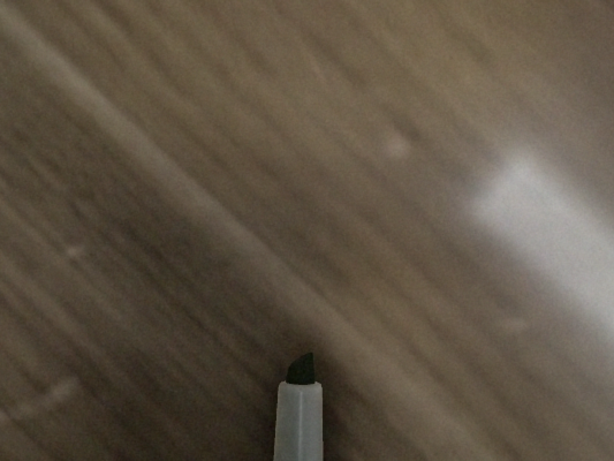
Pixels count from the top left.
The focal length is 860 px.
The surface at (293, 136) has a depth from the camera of 166 mm.
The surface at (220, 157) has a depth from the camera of 169 mm.
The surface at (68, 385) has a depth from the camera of 173 mm.
